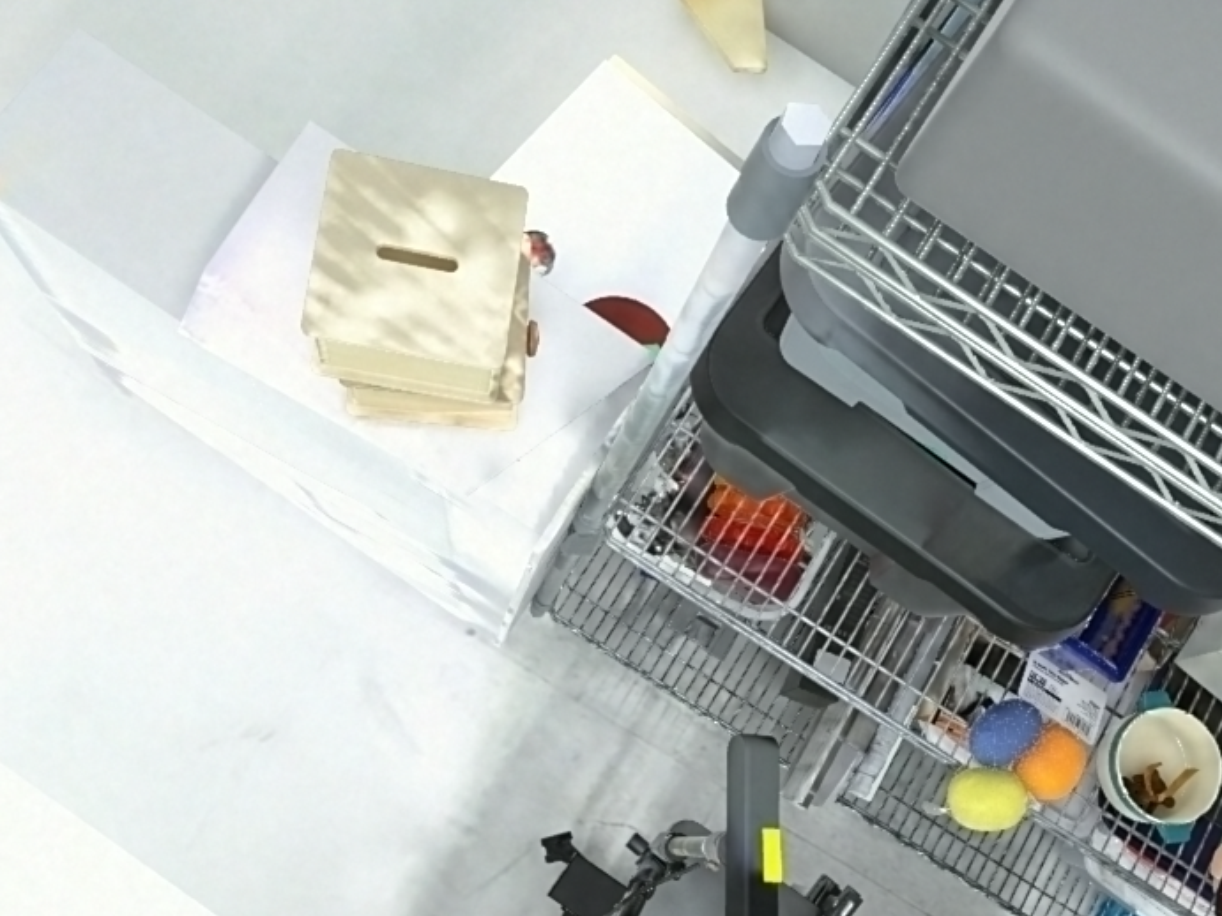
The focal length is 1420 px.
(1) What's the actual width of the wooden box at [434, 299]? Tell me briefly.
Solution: Edge to edge, the wooden box at [434, 299] spans 16.5 centimeters.
